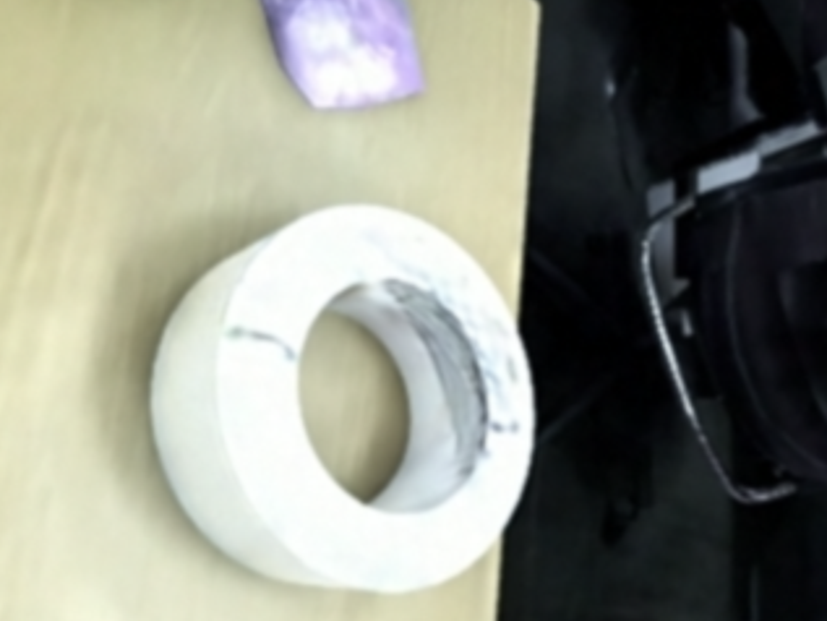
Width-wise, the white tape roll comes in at 13.7 centimetres.
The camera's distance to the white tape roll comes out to 21.5 centimetres.
